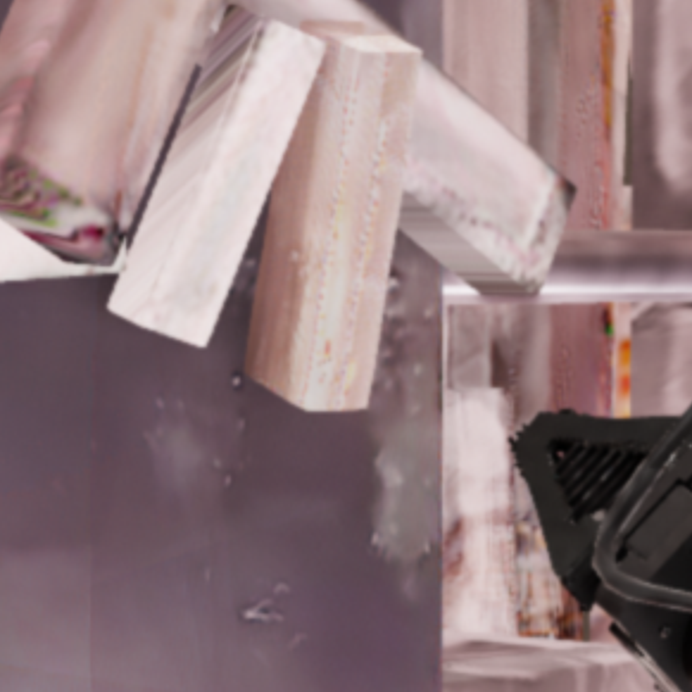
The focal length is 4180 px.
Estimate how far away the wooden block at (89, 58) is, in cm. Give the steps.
Physical span ≈ 6.7 cm
Edges: (2, 23), (182, 96)
Apparent span = sqrt((182 - 2)^2 + (96 - 23)^2) = 194 px
Distance = focal length * physical span / apparent span = 4180 * 6.7 / 194 = 144.4 cm
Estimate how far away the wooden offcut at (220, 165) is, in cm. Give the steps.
Physical span ≈ 11.3 cm
Edges: (155, 330), (278, 21)
Apparent span = sqrt((278 - 155)^2 + (330 - 21)^2) = 333 px
Distance = focal length * physical span / apparent span = 4180 * 11.3 / 333 = 141.8 cm
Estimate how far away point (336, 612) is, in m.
1.553
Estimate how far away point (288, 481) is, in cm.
152.9
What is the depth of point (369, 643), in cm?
156.8
